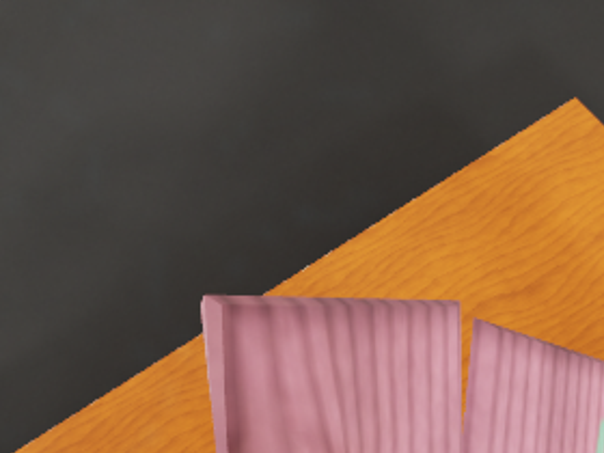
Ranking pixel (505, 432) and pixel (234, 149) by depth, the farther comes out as pixel (234, 149).
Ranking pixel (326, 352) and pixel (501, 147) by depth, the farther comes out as pixel (501, 147).
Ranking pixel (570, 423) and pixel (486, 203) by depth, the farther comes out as pixel (486, 203).
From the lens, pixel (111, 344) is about 51.8 centimeters away.
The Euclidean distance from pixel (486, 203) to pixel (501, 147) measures 2.9 centimeters.
